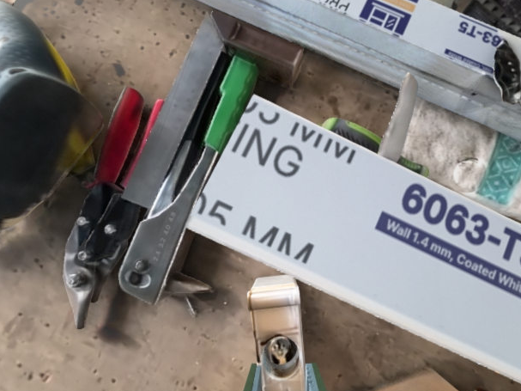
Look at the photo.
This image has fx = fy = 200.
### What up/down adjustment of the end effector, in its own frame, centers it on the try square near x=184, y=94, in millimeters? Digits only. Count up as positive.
234

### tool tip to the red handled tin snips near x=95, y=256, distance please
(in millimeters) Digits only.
196

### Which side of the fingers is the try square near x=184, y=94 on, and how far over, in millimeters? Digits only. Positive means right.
-95

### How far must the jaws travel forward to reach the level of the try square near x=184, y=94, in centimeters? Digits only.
3.6

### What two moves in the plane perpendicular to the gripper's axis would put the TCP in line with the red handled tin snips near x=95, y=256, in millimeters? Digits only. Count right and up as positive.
(-174, 79)

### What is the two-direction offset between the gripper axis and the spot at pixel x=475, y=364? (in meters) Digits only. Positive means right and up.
(0.193, -0.030)

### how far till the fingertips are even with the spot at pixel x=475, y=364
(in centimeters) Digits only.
7.1

